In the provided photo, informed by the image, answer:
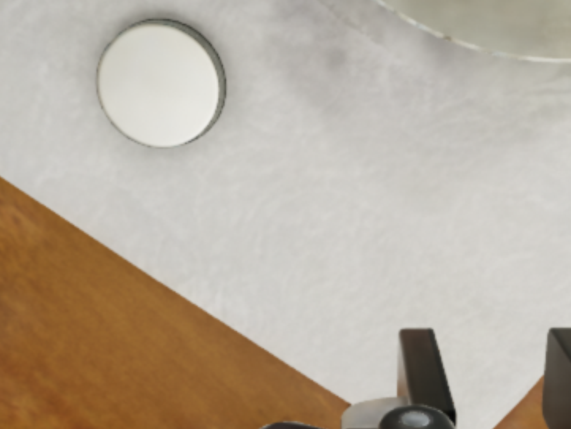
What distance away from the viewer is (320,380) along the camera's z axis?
1.023 feet

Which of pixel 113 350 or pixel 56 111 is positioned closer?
pixel 56 111

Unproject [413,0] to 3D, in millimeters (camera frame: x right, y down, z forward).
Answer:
(40, -67, 252)

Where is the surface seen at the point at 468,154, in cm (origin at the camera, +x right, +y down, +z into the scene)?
(6.6, -2.2, 28.6)

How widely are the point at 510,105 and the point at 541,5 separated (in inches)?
1.45

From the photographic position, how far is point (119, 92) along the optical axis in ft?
0.910

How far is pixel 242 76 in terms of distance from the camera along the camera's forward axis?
0.284 m

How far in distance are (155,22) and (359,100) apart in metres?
0.073

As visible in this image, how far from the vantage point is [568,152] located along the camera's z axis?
28.4 cm

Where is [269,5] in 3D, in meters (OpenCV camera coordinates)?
(-0.005, -0.071, 0.278)

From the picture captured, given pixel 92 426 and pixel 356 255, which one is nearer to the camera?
pixel 356 255

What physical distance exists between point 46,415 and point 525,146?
0.214m

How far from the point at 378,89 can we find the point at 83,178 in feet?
0.364

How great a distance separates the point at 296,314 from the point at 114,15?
12.5cm

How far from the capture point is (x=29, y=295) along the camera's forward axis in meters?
0.311

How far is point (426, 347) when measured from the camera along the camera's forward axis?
0.503 feet

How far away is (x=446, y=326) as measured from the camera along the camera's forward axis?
30.3 cm

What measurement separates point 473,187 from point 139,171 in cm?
12.1

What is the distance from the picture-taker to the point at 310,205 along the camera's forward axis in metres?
0.294

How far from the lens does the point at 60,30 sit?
284 millimetres
